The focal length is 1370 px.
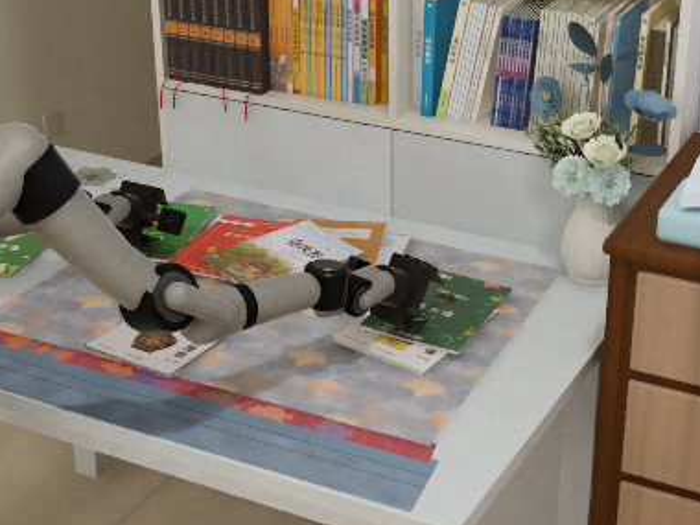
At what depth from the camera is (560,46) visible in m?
2.321

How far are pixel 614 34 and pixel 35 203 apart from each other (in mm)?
1071

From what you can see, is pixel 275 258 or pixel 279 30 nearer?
pixel 275 258

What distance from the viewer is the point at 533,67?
2.387 meters

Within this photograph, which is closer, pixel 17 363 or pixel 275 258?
pixel 17 363

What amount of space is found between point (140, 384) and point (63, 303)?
0.299 meters

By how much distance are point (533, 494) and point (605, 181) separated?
0.761 m

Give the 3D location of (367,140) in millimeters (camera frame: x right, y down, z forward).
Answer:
(32, -225, 2530)

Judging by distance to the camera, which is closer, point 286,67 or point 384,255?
point 384,255

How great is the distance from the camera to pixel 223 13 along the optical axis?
2573 mm

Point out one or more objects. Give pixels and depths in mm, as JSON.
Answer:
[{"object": "white vase", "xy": [592, 179], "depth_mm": 2209}, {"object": "white panel", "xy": [256, 150], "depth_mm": 2661}]

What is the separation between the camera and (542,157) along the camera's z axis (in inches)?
93.35

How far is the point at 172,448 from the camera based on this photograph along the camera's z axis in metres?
1.918

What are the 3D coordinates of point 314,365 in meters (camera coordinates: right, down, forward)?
(-0.054, 0.155, 2.090)

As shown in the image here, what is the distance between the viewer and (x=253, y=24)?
2.551m

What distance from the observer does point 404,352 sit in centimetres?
209.8

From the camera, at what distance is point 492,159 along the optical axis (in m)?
2.419

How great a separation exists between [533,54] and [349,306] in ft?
2.140
